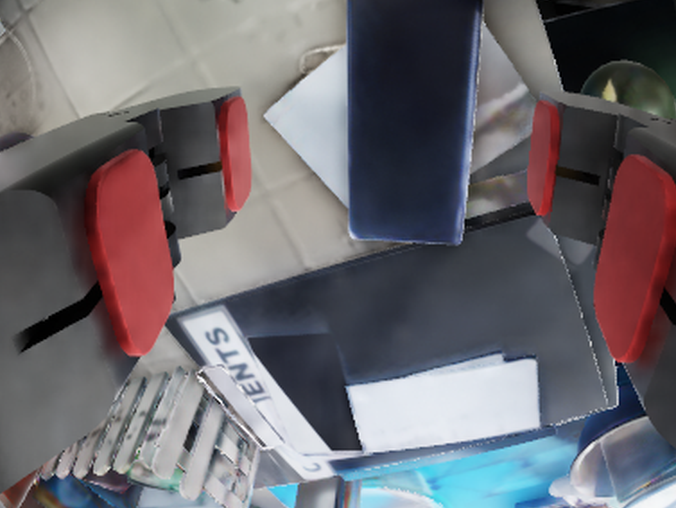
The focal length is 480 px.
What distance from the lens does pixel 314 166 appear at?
27.9 cm

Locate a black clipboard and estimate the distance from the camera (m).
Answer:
(345, 324), 0.344 m

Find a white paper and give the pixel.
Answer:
(431, 410)

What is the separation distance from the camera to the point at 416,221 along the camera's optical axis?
0.280 metres

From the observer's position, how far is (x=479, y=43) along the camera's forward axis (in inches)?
8.77

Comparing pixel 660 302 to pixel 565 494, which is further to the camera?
pixel 565 494

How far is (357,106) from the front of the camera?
249 millimetres

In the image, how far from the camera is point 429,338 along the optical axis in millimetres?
343

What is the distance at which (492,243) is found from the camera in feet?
0.970

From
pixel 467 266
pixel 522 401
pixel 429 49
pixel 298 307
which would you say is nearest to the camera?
pixel 429 49

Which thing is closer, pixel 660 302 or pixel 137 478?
pixel 660 302

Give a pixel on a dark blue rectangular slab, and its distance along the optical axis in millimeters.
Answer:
[388,182], 269 millimeters

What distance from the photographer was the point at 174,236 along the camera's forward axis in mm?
121

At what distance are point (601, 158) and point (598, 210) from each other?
1.5 centimetres

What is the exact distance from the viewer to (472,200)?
288 millimetres

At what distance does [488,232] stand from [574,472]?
474 millimetres

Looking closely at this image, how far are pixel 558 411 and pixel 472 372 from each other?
0.103 meters

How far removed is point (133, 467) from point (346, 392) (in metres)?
0.224

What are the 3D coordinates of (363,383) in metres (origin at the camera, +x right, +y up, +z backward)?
(0.020, -0.105, -0.375)

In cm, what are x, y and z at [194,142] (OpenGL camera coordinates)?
(-4.0, 3.1, -12.6)
